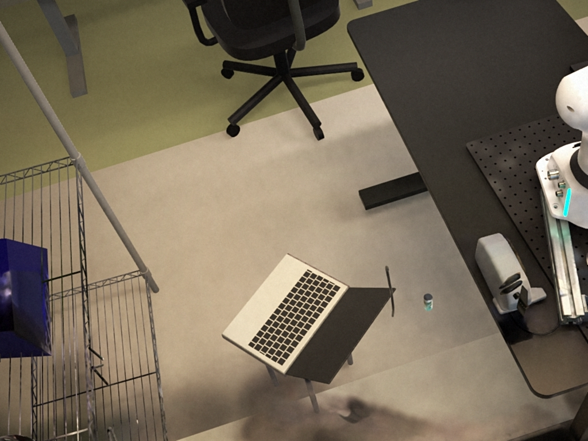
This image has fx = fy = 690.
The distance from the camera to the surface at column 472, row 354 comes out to 2.19m.
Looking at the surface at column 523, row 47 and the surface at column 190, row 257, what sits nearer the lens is the surface at column 523, row 47.
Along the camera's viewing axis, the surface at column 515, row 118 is 1.72m out.
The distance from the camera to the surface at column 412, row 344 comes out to 2.24m.
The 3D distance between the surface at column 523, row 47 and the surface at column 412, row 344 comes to 0.97m.
